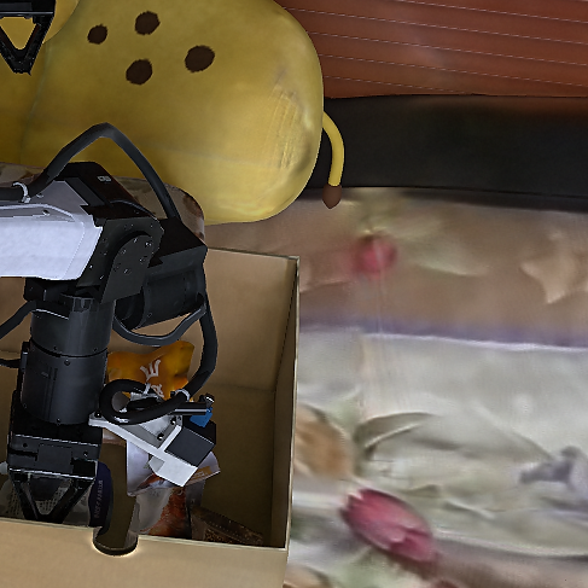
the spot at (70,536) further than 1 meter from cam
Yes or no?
Yes.
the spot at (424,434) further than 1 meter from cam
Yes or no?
Yes.
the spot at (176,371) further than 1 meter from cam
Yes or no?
Yes.
